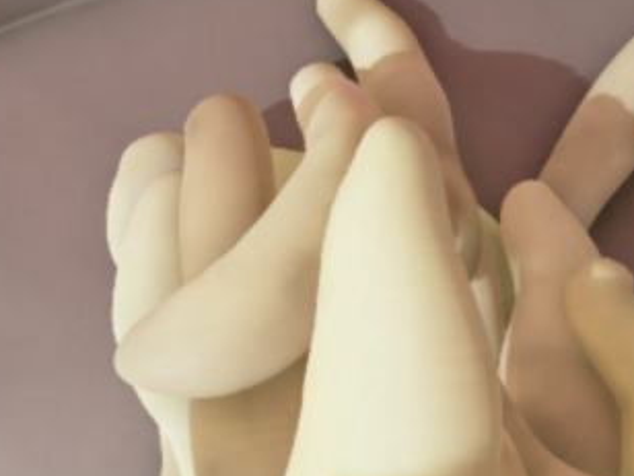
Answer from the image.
the spot at pixel [348, 378] distance from lens: 0.08 meters
the spot at pixel [153, 153] distance from lens: 0.22 meters
the spot at pixel [134, 192] distance from lens: 0.21 meters
the spot at pixel [235, 277] distance from lens: 0.15 meters
the spot at pixel [390, 130] distance from lens: 0.10 meters
the spot at pixel [217, 338] distance from lens: 0.14 meters
